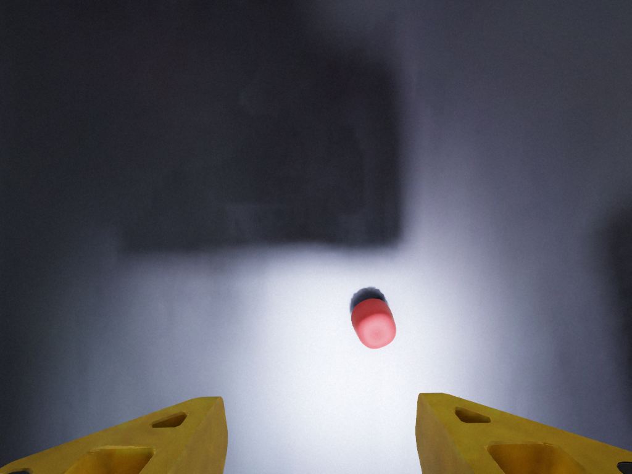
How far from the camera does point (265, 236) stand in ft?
0.53

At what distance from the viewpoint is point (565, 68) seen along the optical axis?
15.4 cm

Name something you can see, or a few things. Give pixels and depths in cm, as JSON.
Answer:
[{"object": "small red cap", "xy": [366, 323], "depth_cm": 15.3}]

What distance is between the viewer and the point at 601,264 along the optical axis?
165 mm

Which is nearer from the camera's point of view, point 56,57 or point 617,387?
point 56,57

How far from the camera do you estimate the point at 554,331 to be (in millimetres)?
169

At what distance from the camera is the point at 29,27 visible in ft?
0.49

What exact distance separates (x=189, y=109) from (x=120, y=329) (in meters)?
0.09

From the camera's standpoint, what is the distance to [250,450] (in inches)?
6.93

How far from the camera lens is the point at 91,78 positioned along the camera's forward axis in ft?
0.50

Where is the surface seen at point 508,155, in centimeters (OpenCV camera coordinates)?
(7.0, -3.0, 15.8)

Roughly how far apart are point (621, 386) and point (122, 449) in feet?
0.61

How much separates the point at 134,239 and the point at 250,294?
48mm

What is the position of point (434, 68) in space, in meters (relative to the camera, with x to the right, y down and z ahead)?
(0.042, -0.060, 0.153)

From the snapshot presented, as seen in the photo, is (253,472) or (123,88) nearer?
(123,88)

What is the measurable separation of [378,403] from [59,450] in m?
0.13

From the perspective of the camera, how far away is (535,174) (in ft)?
0.52
